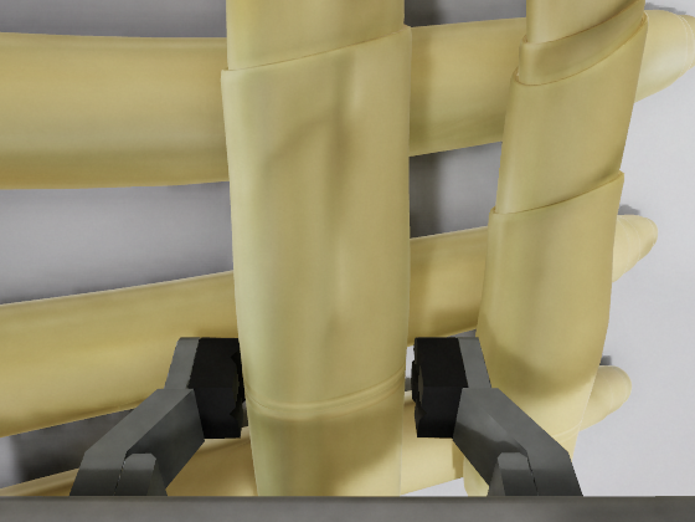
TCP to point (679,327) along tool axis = 93 mm
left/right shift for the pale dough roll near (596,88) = 59 mm to the right
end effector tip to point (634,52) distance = 97 mm
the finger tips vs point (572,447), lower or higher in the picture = higher
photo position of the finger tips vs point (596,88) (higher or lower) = lower
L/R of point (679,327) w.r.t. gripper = right
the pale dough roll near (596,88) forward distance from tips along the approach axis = 27 mm
